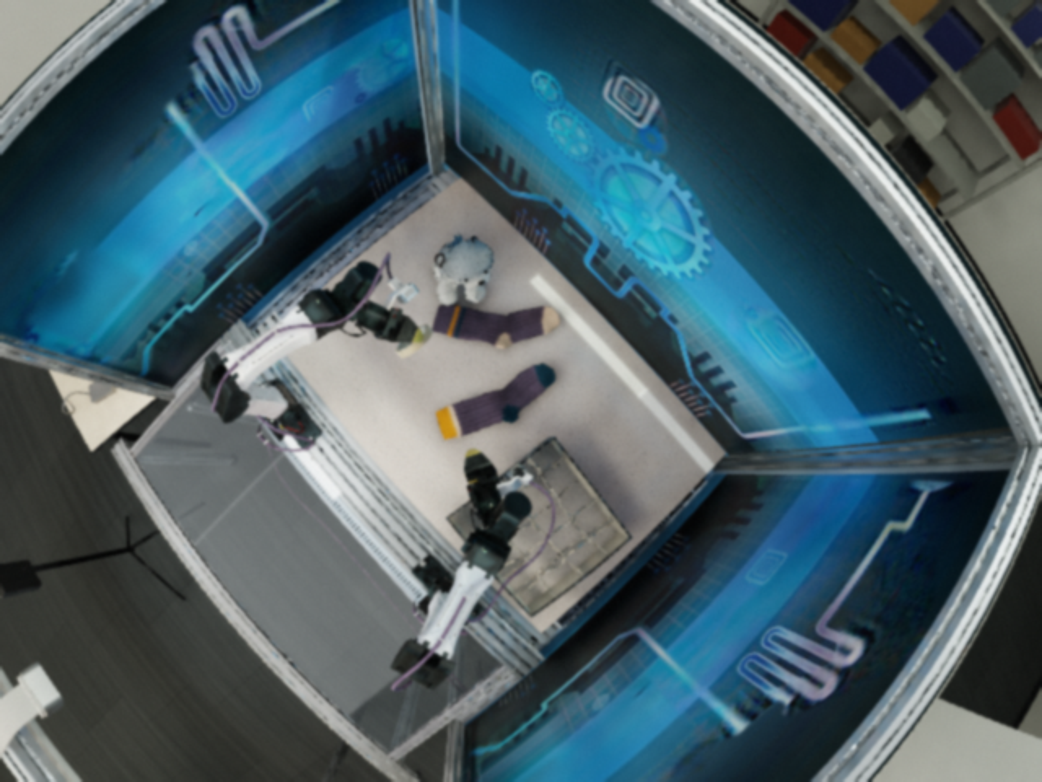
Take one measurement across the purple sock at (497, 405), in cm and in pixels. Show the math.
Physical span ~ 31.9 cm
Opposite edges: (441, 432), (555, 378)
Span in pixels = sqrt((555 - 441)**2 + (432 - 378)**2) = 126 px
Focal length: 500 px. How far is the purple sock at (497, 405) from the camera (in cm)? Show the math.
Depth = focal length * physical span / span in pixels = 500 * 31.9 / 126 = 126.6 cm
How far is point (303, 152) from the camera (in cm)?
94.5
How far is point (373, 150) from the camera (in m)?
1.133
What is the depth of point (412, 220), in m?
1.335
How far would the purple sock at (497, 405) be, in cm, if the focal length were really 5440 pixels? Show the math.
Depth = focal length * physical span / span in pixels = 5440 * 31.9 / 126 = 1377.3 cm
